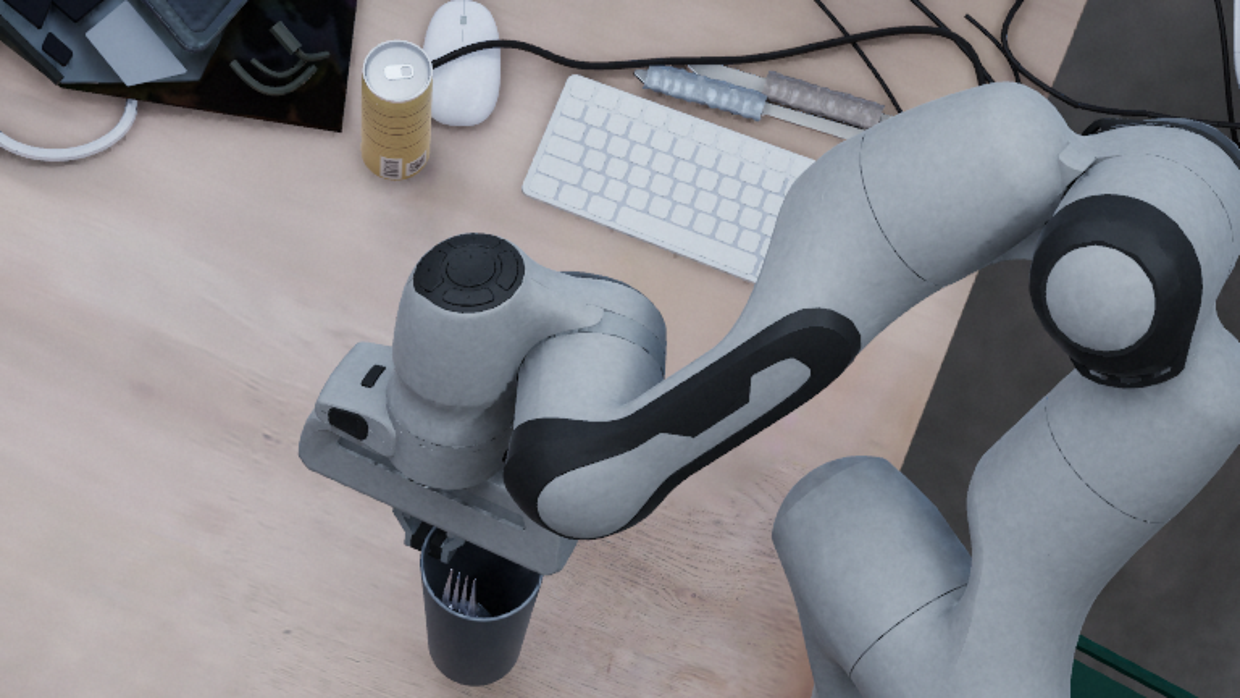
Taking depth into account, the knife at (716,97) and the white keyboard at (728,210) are ten centimetres apart.
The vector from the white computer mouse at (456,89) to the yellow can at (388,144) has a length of ten centimetres.
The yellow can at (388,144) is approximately five centimetres in width.
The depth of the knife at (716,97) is three hundred eighteen centimetres.
